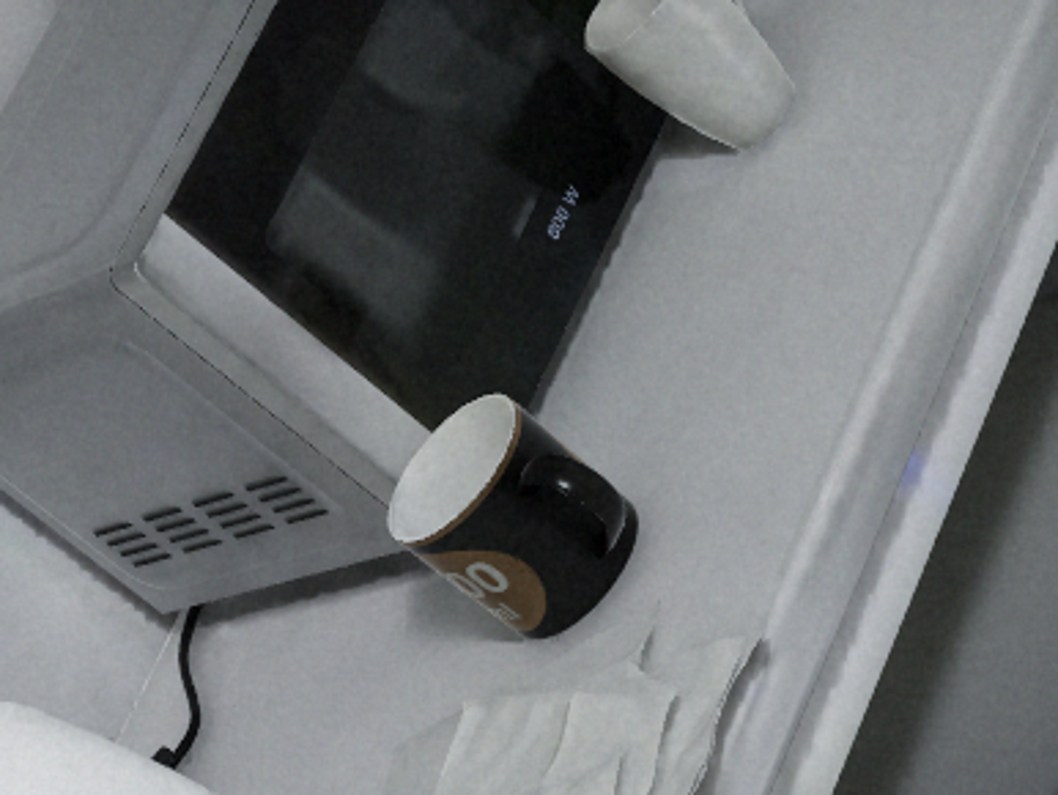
Could you estimate how far the white cup at pixel [700, 58] is from the camera? Report lengths in m. 2.36m
Estimate the true distance between the black mug at pixel [461, 522] and the white paper towel at pixel [678, 749]. Report lengths in m. 0.19m
How about the black mug at pixel [461, 522], does it exceed 0.2m across? Reply YES or NO. NO
